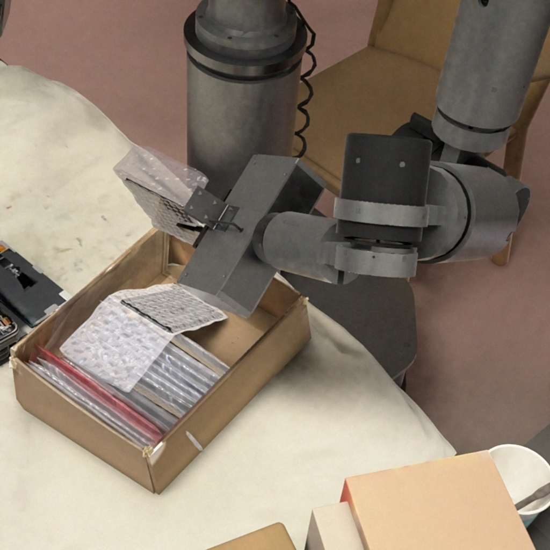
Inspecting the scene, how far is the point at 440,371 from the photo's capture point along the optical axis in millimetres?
2067

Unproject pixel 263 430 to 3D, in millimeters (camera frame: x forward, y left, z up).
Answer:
(1029, 13, -176)

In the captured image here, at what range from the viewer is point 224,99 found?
1213 mm

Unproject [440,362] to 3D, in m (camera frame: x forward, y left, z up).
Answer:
(2.086, -0.378, -0.200)

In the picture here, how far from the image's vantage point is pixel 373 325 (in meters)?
1.650

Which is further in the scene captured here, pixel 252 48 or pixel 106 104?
pixel 106 104

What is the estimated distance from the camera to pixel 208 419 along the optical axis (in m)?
0.974

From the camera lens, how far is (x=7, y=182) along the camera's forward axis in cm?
128.1

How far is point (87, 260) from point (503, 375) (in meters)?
1.193

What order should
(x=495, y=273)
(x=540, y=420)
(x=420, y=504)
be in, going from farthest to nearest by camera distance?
(x=495, y=273), (x=540, y=420), (x=420, y=504)

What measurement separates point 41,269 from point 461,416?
1.139 meters

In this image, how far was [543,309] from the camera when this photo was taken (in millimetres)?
2222

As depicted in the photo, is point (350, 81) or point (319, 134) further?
point (350, 81)

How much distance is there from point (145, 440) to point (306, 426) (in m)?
0.207

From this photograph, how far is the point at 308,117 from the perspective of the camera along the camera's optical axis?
1430mm

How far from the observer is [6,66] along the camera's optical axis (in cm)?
146.3

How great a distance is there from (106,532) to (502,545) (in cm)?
40.2
